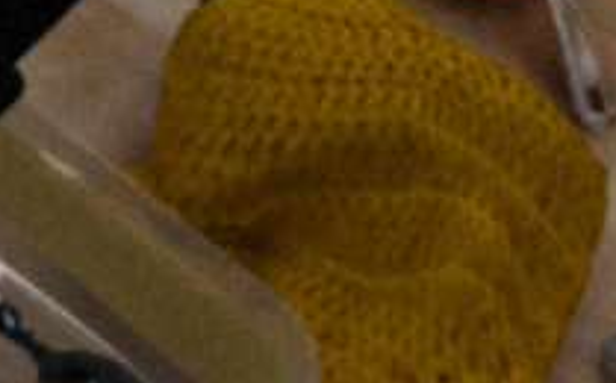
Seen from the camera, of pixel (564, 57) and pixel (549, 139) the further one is pixel (564, 57).
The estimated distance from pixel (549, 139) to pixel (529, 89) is 19 millimeters.
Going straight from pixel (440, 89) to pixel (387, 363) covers 95 millimeters.
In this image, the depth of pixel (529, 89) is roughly 456 millimeters.
